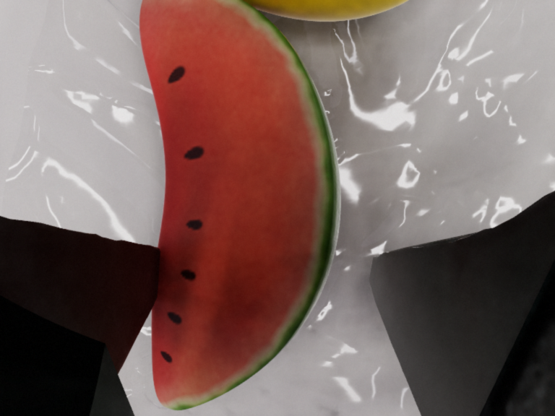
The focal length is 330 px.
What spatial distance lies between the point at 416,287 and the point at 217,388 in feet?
0.214

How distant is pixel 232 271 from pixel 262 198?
24mm

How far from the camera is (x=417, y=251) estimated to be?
0.078 meters

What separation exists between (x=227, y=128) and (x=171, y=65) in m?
0.033

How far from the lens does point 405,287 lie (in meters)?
0.085

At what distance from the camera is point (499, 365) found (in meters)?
0.051

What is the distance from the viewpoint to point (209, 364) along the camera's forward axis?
9.9 centimetres

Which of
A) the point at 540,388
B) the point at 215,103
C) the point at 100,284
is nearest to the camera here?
the point at 540,388

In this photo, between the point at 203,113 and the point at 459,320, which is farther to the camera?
the point at 203,113

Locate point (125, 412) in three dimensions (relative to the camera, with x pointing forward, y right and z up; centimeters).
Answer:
(1.7, -0.8, -1.1)

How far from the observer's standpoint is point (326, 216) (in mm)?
86

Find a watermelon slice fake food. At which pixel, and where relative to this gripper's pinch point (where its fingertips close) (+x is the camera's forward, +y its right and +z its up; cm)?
(222, 201), offset (-0.9, -1.2, 1.5)

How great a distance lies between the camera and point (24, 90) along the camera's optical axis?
155 millimetres

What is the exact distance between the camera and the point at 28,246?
0.055m

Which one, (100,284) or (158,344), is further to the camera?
(158,344)

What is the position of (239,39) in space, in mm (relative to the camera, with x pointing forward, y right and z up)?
(100, -12, 52)

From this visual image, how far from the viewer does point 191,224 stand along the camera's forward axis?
0.348ft
